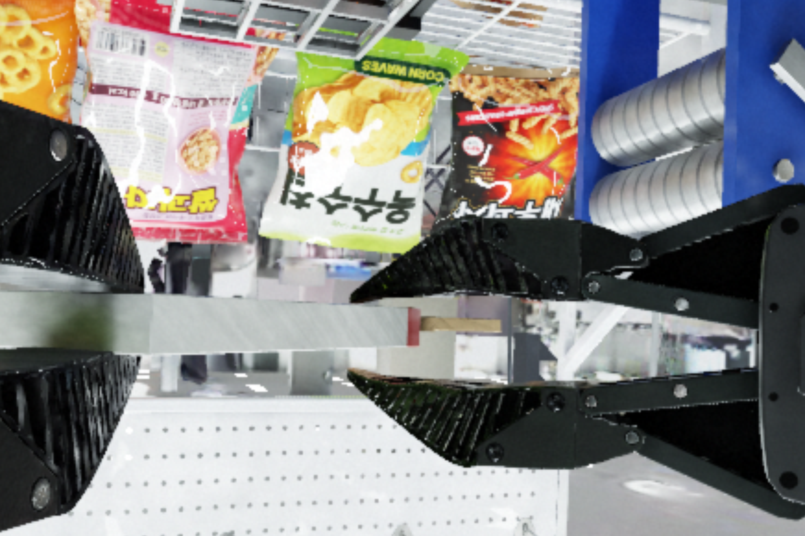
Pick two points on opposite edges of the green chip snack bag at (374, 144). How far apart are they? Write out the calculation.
Actual size ≈ 14.1 cm
Endpoints: (284, 127), (427, 155)
Size in the image = √((427 − 284)² + (155 − 127)²) = 146 px
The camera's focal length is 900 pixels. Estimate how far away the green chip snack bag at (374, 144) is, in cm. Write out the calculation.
Distance from the camera = focal length × actual size ÷ size in the image = 900 × 14.1 ÷ 146 = 86.9 cm
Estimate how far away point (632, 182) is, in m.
0.52
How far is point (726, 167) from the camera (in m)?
0.43
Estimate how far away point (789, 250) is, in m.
0.24
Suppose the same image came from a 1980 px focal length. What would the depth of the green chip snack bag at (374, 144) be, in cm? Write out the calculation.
Distance from the camera = focal length × actual size ÷ size in the image = 1980 × 14.1 ÷ 146 = 191.2 cm
